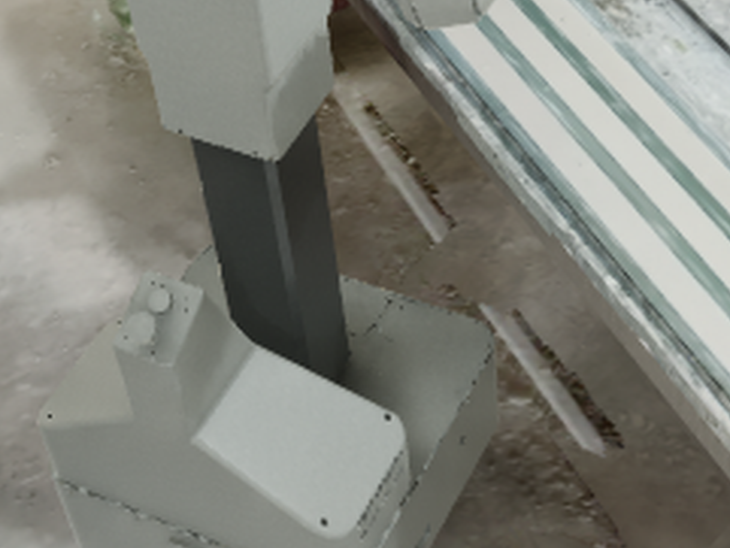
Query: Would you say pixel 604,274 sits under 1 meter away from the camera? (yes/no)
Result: no
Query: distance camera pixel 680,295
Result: ~1.94 meters
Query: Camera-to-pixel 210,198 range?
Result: ~2.22 meters
